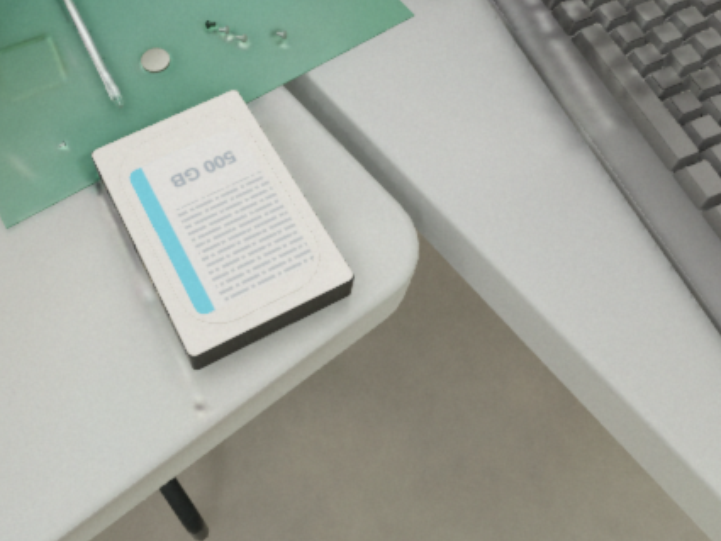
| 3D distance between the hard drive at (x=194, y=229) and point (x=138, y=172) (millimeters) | 52 |
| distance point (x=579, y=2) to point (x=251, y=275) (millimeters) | 284 |
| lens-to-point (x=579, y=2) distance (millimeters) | 534 |
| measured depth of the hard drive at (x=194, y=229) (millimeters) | 440 |
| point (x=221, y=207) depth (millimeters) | 448 |
